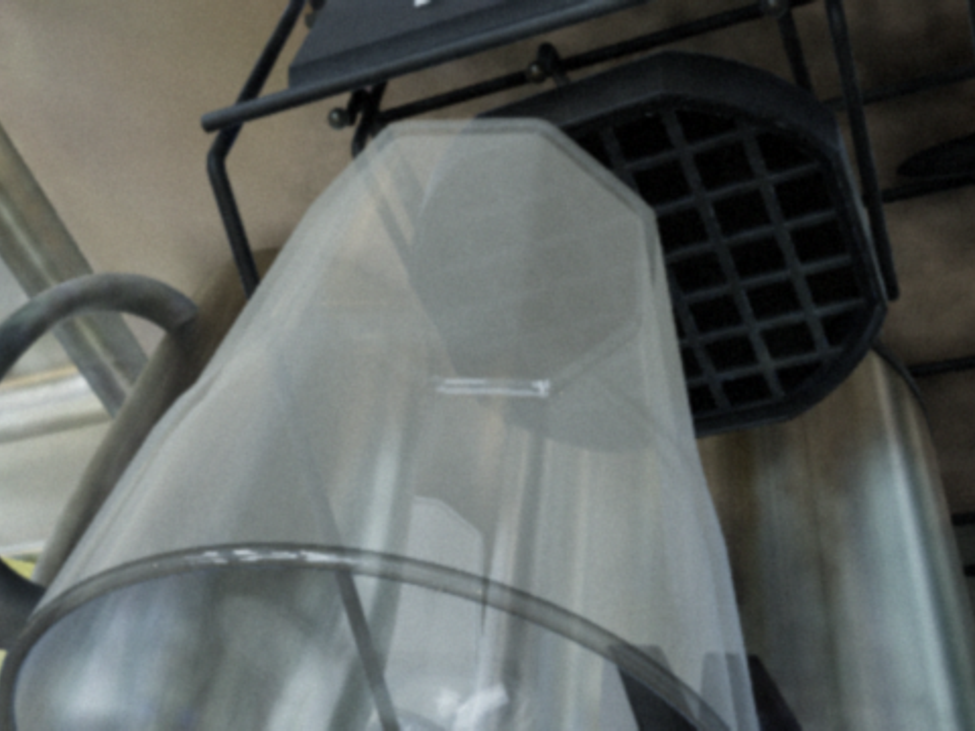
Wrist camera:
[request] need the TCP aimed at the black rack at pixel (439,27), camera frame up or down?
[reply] Up.
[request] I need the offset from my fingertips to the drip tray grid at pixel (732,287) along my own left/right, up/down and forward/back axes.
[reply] Right: 4.0 centimetres; up: 4.1 centimetres; forward: 14.9 centimetres.
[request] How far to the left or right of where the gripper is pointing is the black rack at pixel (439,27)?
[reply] Left: 3.1 centimetres.
